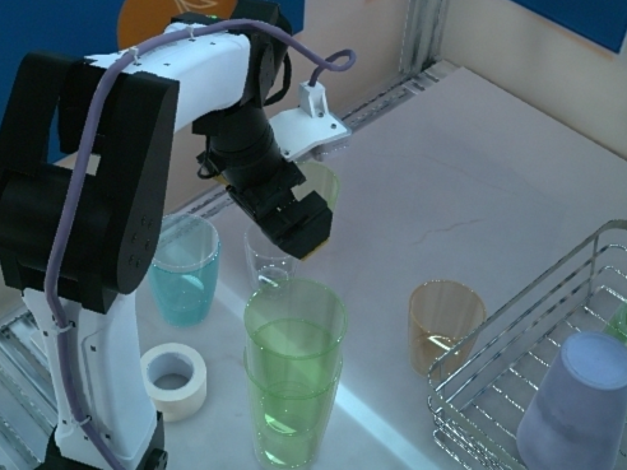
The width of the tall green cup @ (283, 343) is 0.079 metres.
